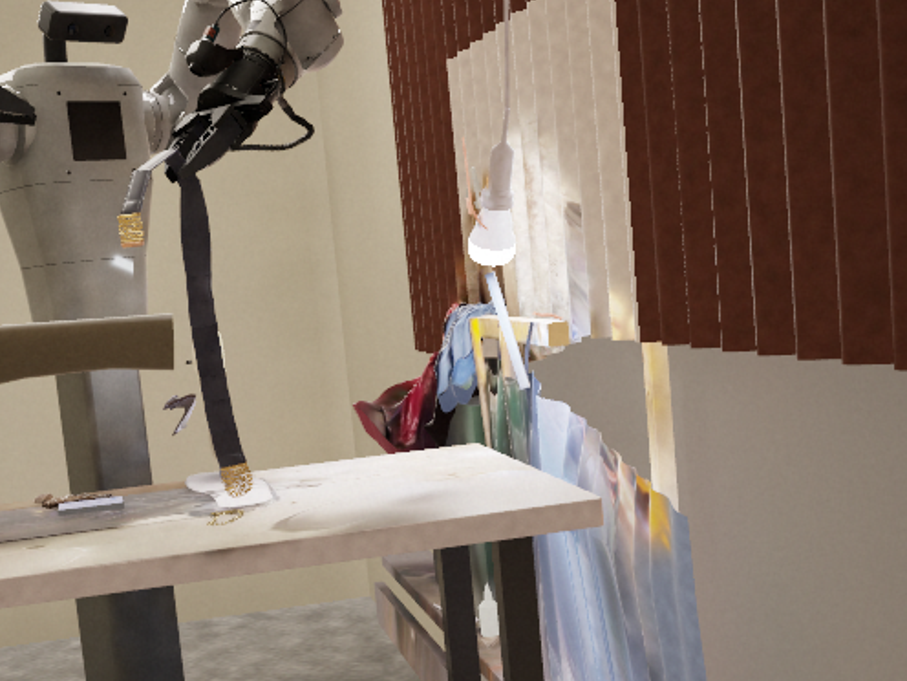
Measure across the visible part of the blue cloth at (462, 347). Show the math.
Physical size: about 18.2 cm
Opposite edges: (444, 411), (475, 303)
Apparent size = sqrt((475 - 444)^2 + (411 - 303)^2) = 112 px
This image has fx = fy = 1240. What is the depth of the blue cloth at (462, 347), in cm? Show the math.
Depth = focal length * physical size / apparent size = 1240 * 18.2 / 112 = 201.5 cm
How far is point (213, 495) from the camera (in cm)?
157.7
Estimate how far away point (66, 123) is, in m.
1.742
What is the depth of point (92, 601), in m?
1.882
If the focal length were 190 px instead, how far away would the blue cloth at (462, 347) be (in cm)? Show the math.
Depth = focal length * physical size / apparent size = 190 * 18.2 / 112 = 30.9 cm
